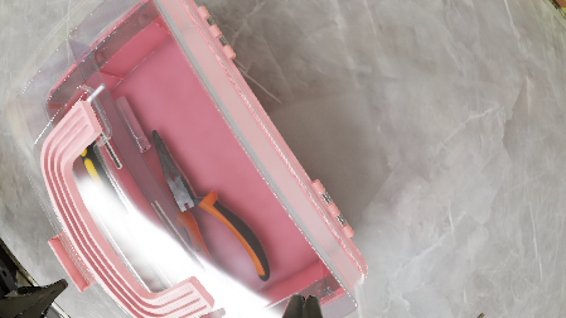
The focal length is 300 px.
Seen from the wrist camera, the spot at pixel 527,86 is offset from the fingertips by 24cm to the right.
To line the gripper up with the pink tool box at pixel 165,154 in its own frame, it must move 4cm up.
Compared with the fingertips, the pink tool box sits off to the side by 6cm to the left.
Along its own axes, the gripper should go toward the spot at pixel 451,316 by 17cm to the right and 20cm down.
